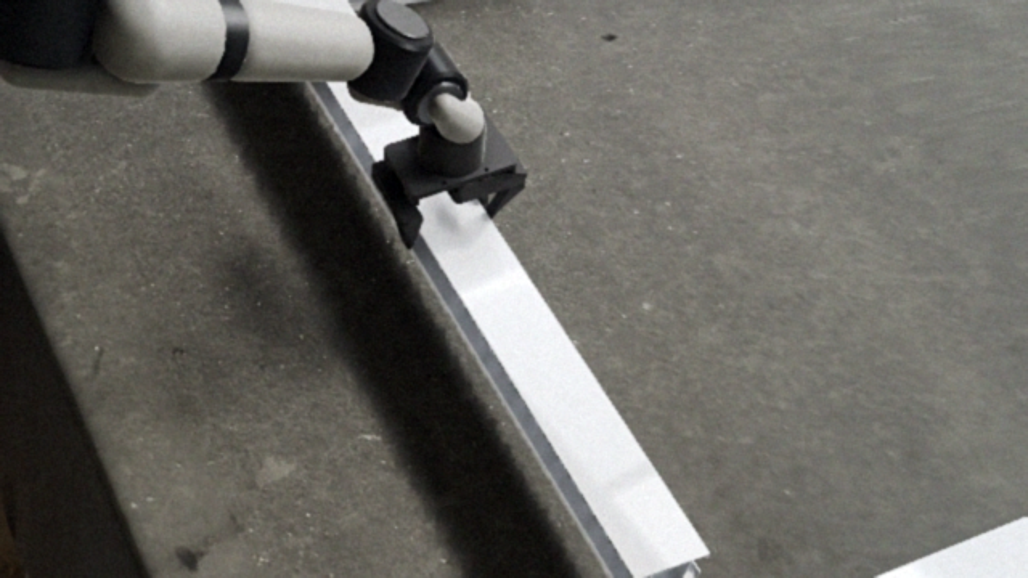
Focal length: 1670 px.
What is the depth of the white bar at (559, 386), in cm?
143.7
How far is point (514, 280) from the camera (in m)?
1.472
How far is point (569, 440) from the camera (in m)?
1.361
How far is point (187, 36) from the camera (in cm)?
114.2
